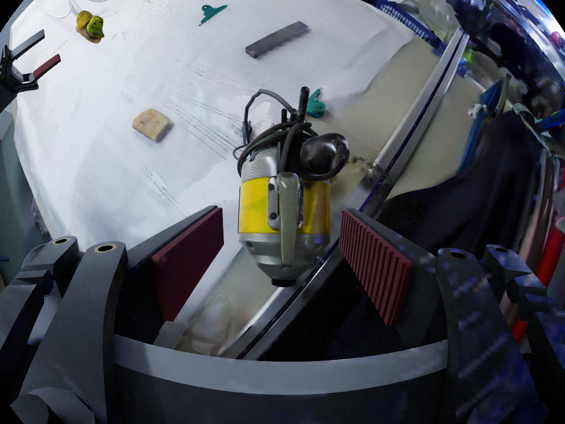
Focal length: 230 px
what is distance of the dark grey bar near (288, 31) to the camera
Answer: The dark grey bar near (288, 31) sits about 59.2 centimeters away.
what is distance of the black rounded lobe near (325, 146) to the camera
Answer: The black rounded lobe near (325, 146) sits about 19.4 centimeters away.
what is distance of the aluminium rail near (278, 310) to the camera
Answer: The aluminium rail near (278, 310) sits about 50.0 centimeters away.
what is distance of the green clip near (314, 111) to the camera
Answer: The green clip near (314, 111) sits about 54.2 centimeters away.
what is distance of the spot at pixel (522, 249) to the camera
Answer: The spot at pixel (522, 249) sits about 41.9 centimeters away.
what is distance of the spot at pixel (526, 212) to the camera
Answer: The spot at pixel (526, 212) sits about 48.5 centimeters away.
